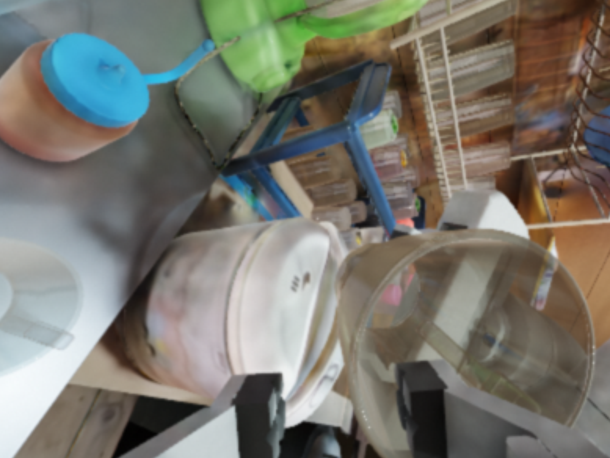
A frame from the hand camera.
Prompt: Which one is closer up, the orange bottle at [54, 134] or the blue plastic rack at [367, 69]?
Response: The orange bottle.

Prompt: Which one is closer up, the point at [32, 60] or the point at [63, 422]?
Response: The point at [32, 60].

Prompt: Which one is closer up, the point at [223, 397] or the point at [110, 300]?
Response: The point at [223, 397].

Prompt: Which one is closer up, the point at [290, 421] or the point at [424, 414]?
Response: The point at [424, 414].

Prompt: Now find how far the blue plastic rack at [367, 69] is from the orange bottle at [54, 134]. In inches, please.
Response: 18.9 inches.

